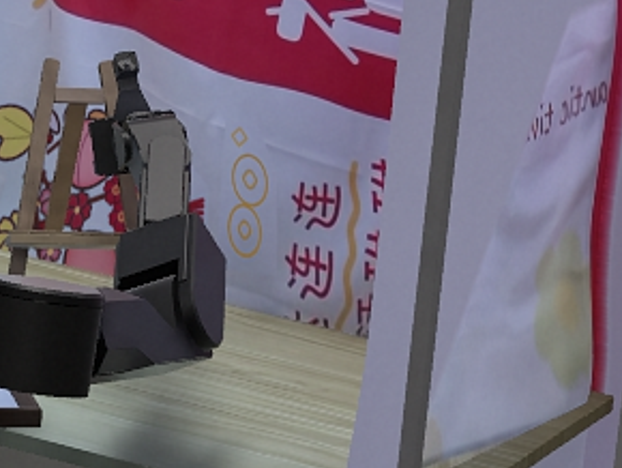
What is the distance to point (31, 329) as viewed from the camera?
366.0cm

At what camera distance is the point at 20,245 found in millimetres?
4396

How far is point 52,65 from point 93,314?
0.815m

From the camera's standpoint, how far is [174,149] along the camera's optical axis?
4.238 meters

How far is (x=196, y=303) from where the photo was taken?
158.32 inches

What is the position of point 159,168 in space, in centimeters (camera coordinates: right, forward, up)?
(-16.9, 421.0, 7.3)

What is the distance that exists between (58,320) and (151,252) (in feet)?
1.458

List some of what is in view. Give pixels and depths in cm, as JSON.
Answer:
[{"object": "light wooden easel stand", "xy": [54, 217], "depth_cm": 457.8}]

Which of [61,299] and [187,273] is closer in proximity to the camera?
[61,299]

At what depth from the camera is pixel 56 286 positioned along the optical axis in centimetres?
370.7

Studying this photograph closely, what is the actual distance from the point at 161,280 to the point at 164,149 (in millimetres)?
233

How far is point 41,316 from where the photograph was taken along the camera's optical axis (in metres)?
3.660

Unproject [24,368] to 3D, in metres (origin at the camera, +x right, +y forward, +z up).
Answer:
(-0.278, 3.663, -0.130)

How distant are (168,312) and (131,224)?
452mm

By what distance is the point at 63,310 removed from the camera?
3665 mm

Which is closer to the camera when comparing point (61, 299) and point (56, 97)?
point (61, 299)

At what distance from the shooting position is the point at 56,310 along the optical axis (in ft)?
12.016

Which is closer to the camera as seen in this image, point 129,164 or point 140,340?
point 140,340
